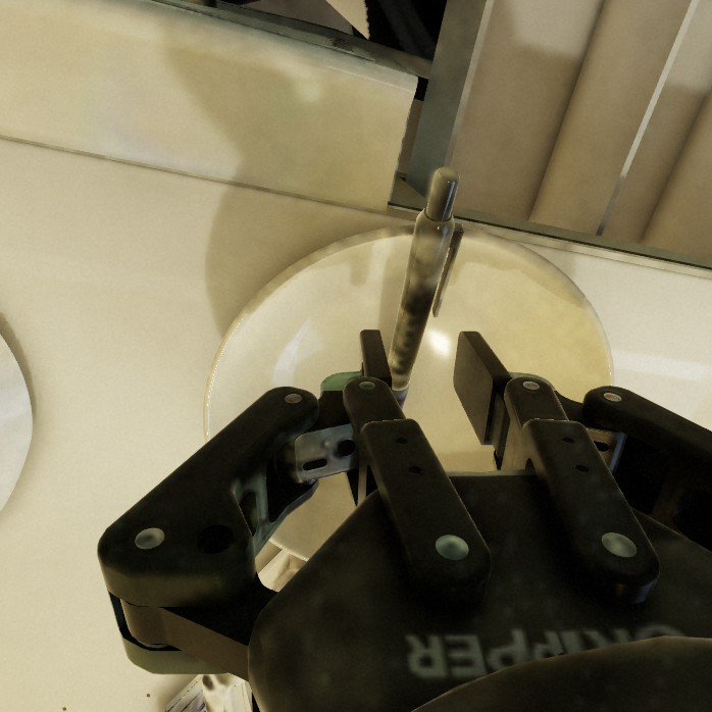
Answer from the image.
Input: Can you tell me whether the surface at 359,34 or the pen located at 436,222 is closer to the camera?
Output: I'd say the pen located at 436,222.
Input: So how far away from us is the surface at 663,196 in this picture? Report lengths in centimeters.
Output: The camera is 31.9 cm from the surface at 663,196.
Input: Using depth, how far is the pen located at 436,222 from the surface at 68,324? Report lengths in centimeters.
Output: Estimated: 15.9 cm.
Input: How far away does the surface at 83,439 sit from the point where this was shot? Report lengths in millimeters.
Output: It's roughly 230 mm from the lens.
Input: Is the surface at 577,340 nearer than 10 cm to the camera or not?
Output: No.
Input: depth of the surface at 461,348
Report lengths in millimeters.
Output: 166 mm or so.
